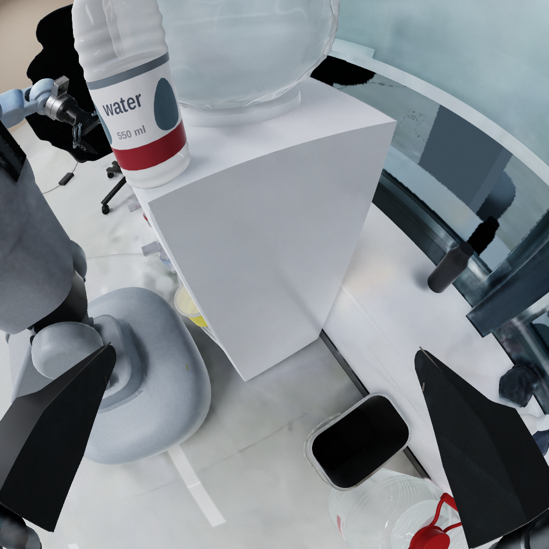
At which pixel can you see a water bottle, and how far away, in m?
(151, 132), 0.160 m

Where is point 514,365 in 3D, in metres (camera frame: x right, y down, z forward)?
(0.685, 0.261, 0.531)

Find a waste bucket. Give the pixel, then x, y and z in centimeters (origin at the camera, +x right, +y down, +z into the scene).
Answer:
[347, 450], at (24.7, 59.8, 76.7)

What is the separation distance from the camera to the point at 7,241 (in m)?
0.199

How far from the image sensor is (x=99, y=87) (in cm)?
11.9

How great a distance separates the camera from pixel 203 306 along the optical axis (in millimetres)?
372

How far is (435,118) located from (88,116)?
89.6 cm

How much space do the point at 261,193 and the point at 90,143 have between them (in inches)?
45.75

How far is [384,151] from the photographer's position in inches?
12.60

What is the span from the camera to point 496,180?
461 millimetres

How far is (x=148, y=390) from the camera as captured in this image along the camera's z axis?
0.638 m

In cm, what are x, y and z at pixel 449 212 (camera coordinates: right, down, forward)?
(48.9, -17.3, 63.8)

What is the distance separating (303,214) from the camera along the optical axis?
335 mm

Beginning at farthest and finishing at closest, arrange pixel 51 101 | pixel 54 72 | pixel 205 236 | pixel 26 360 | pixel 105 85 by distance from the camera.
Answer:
pixel 54 72
pixel 51 101
pixel 26 360
pixel 205 236
pixel 105 85

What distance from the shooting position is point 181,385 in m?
0.659

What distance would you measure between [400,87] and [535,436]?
101.2cm

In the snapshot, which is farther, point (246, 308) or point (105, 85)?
point (246, 308)

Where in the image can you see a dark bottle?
(438, 279)

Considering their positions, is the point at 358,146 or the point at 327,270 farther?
the point at 327,270

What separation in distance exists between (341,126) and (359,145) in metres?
0.036
